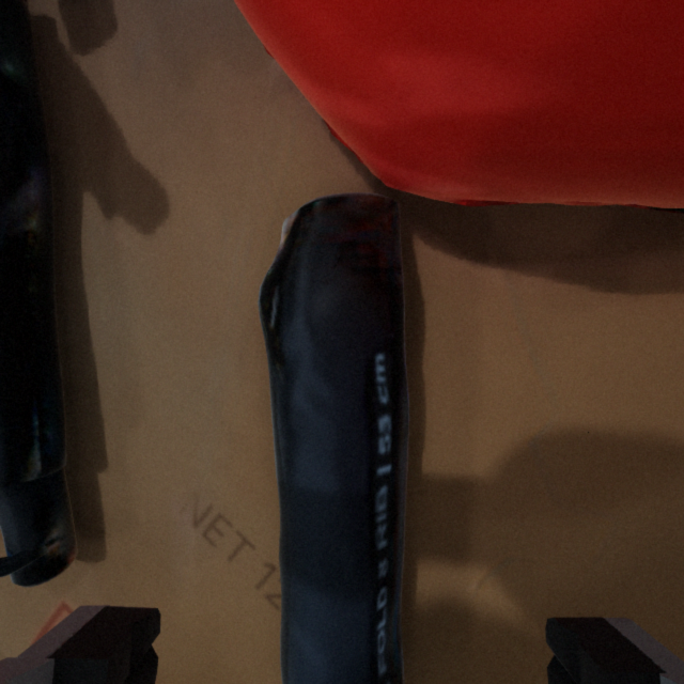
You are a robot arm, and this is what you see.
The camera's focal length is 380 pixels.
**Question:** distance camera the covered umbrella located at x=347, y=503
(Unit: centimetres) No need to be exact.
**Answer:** Approximately 14cm

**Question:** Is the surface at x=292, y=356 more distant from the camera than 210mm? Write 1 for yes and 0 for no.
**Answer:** 0

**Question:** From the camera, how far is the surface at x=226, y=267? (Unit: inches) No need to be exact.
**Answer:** Approximately 8in

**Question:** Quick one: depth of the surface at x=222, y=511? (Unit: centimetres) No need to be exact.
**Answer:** Approximately 21cm

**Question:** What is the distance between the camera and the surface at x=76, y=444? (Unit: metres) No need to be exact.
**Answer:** Approximately 0.23m

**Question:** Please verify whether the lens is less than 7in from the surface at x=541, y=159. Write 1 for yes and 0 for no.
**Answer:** 1

